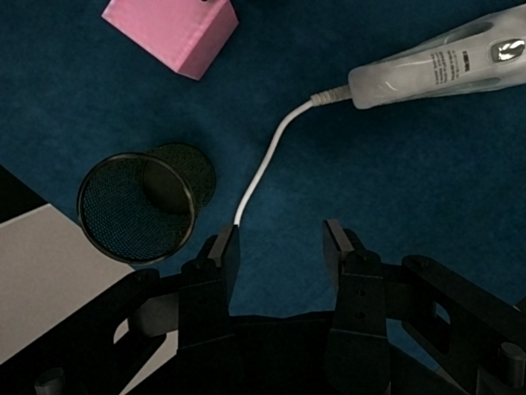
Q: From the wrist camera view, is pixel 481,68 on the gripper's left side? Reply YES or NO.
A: NO
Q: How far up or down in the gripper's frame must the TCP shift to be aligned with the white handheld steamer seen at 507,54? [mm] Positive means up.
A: 103
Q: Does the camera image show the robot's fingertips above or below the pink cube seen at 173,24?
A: below
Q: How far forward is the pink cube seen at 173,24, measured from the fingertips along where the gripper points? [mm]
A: 109
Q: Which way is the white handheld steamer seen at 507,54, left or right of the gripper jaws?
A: right
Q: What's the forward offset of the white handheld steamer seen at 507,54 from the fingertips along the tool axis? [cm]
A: 8.0
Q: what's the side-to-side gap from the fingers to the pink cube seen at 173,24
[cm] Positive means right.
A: -8.1
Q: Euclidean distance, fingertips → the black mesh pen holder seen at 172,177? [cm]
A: 20.6
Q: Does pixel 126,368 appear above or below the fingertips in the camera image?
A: below
